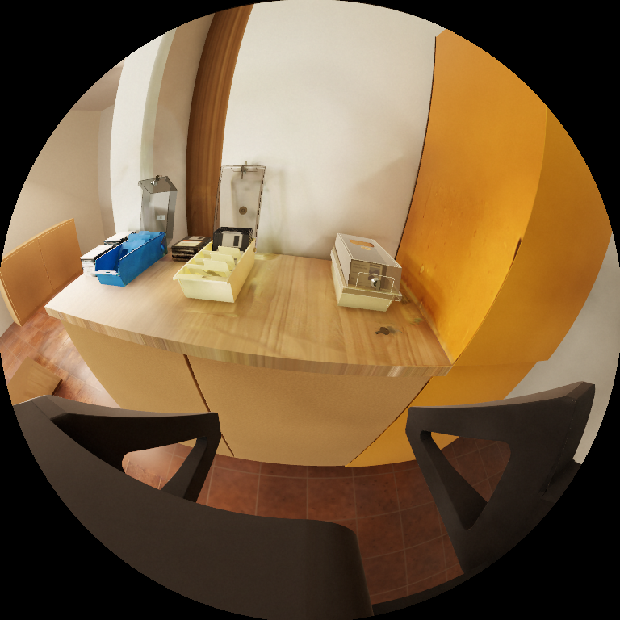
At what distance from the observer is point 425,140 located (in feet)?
1.40

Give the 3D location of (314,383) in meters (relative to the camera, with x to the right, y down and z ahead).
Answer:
(0.008, 0.138, 0.391)

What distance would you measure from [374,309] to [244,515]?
18.53 inches

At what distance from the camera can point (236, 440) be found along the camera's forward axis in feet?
1.98

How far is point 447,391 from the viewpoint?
0.45m

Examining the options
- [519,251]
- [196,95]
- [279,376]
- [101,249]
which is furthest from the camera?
[196,95]

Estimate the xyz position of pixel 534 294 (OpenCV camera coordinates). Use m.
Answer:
(0.416, -0.029, 0.243)

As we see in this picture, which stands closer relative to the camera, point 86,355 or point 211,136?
point 86,355

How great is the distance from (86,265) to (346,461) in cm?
119.1

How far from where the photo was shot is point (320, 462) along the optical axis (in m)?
0.74

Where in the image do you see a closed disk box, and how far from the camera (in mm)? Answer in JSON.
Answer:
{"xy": [355, 282], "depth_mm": 390}

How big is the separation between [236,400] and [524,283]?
24.39 inches

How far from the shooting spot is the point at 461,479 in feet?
0.16

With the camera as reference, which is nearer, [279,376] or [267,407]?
[279,376]

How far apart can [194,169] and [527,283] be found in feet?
3.75

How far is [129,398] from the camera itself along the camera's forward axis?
512mm

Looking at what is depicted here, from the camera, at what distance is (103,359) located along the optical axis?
39.6 centimetres

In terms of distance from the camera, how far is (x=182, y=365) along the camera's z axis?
14.74 inches
